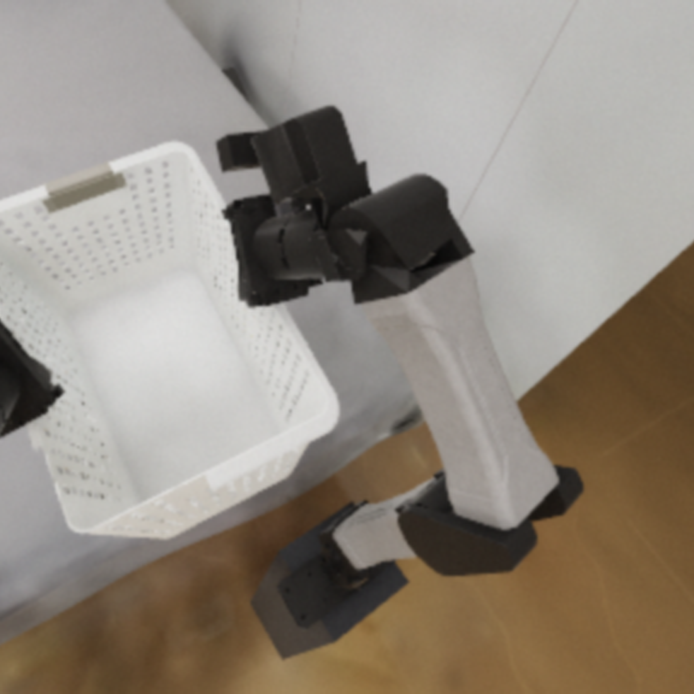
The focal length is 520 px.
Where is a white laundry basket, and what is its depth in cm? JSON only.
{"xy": [165, 348], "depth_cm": 74.9}
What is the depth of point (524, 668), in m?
1.227
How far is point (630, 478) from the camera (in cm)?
154.6
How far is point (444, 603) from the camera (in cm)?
128.3
